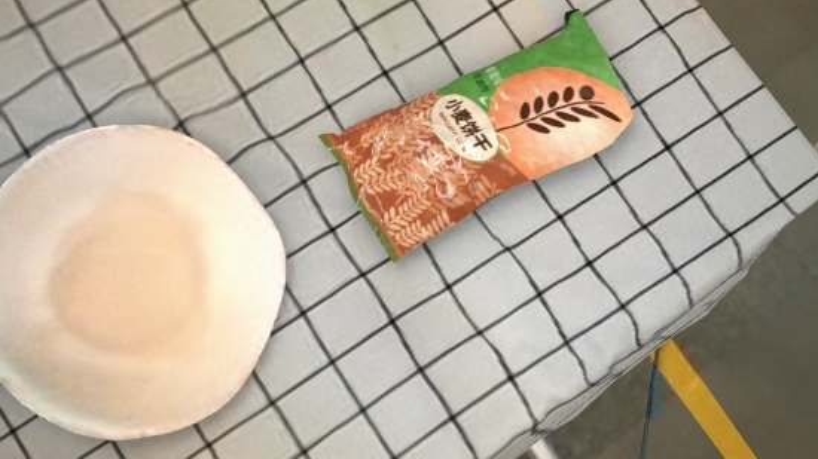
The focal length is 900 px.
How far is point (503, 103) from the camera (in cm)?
60.6
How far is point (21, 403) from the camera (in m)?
0.549
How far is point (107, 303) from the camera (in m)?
0.585
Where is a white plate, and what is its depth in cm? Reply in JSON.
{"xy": [186, 245], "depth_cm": 59.6}
